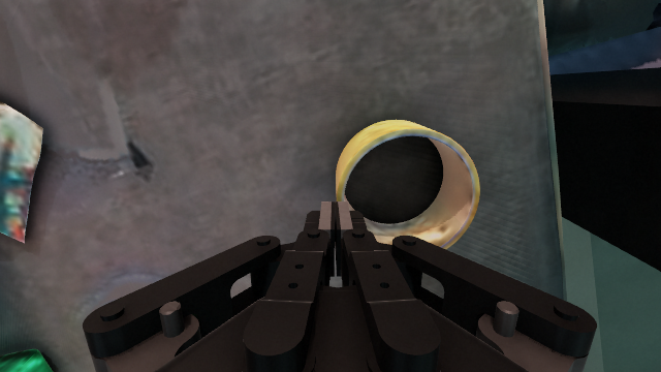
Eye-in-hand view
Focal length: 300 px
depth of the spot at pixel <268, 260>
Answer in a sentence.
The range from the camera to the spot at pixel <268, 260> is 10.6 centimeters.
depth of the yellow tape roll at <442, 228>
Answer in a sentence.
The range from the camera to the yellow tape roll at <442, 228> is 20.3 centimeters.
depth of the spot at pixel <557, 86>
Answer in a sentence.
The range from the camera to the spot at pixel <557, 86> is 40.9 centimeters.
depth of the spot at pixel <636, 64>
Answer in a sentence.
The range from the camera to the spot at pixel <636, 64> is 53.2 centimeters.
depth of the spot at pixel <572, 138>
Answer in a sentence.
The range from the camera to the spot at pixel <572, 138> is 31.9 centimeters.
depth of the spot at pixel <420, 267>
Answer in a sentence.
The range from the camera to the spot at pixel <420, 267> is 10.1 centimeters.
